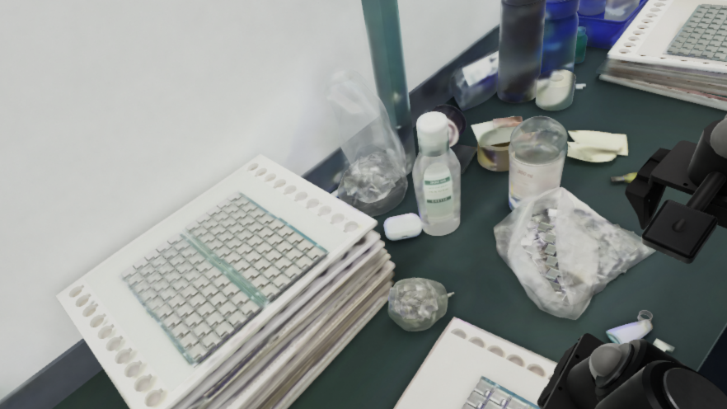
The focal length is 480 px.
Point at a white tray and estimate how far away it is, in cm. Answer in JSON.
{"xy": [522, 358], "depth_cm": 64.0}
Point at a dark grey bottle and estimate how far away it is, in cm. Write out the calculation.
Location: (519, 31)
Edge pixels: (519, 103), (523, 4)
Size in the image = √((523 - 519)² + (103 - 4)²) = 99 px
Physical size ≈ 20.9 cm
Distance = focal length · physical size / size in the image = 480 · 20.9 / 99 = 101.3 cm
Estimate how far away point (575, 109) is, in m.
1.000
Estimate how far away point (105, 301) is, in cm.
65.5
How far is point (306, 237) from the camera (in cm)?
66.2
